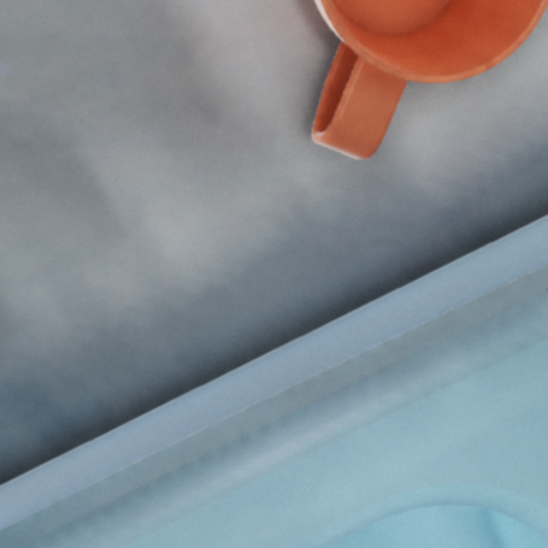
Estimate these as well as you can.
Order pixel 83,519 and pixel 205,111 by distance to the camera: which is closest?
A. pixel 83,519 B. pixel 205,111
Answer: A
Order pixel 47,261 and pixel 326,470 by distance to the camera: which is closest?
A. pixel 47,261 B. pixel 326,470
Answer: B
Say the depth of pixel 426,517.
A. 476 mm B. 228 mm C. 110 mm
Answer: B
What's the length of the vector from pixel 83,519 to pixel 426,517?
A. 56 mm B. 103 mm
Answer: B
